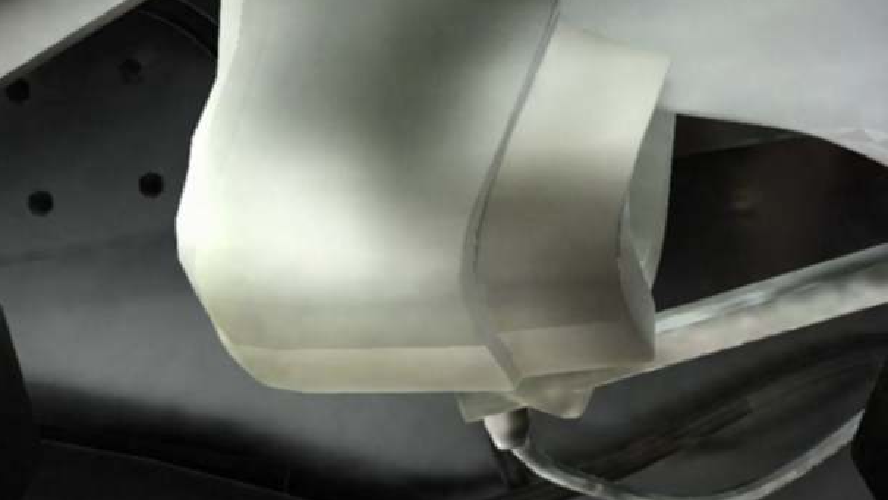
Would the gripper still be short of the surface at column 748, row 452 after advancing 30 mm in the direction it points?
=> Yes.
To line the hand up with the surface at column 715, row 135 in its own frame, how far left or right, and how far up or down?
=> Move 64 mm right and 18 mm down.
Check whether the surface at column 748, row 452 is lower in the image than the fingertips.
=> Yes.
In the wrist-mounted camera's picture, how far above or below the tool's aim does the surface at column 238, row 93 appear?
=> Shift 22 mm up to line up.
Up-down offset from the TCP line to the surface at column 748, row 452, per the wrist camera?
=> 93 mm down relative to the gripper axis.
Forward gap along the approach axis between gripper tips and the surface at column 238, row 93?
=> I'd say 12 mm.
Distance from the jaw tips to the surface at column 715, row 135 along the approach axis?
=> 96 mm or so.
